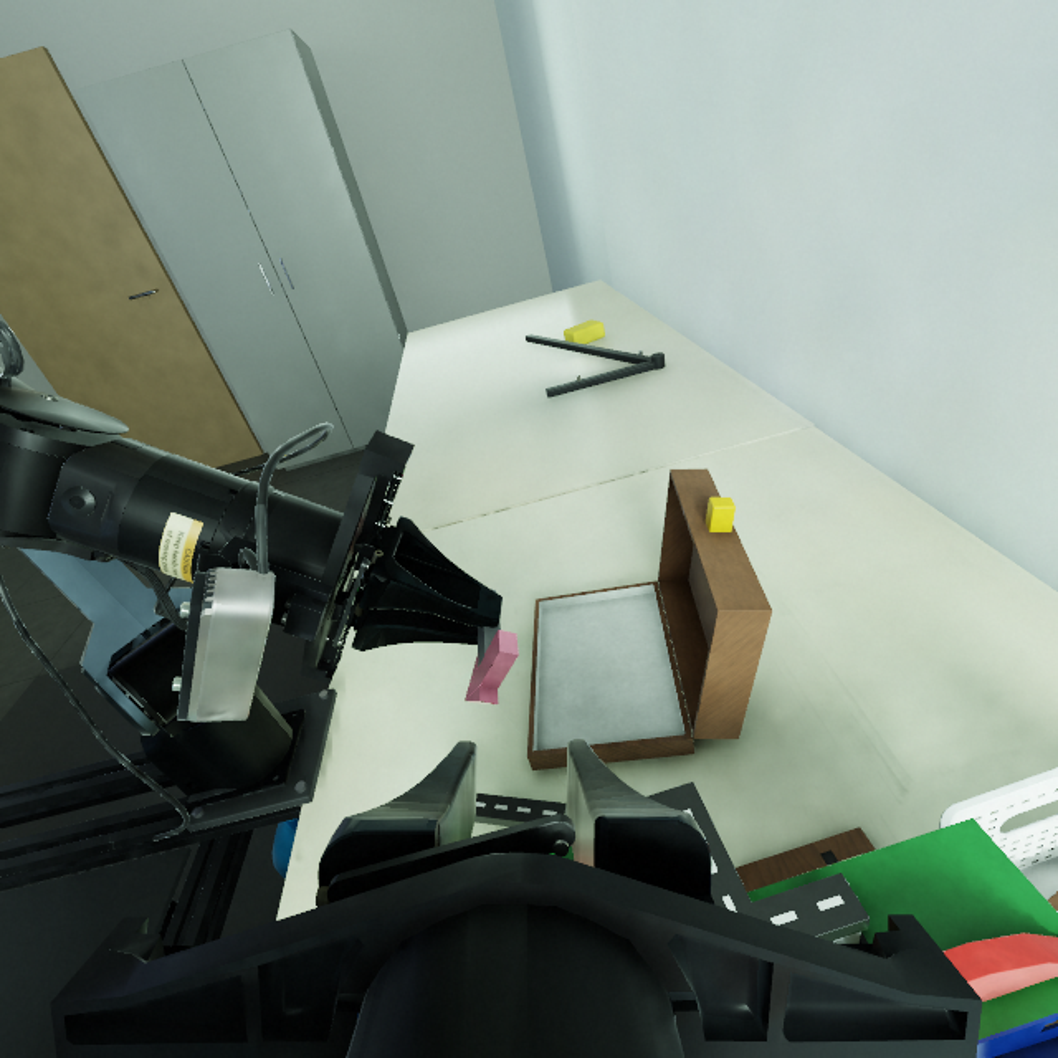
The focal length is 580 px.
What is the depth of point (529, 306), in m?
1.938
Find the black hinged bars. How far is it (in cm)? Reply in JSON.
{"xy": [642, 364], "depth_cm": 118.4}
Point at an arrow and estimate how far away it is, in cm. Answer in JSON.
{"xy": [498, 660], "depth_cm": 27.8}
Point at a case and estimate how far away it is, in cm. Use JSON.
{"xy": [638, 701], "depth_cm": 51.5}
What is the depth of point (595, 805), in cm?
13.6
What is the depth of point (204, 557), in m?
0.249
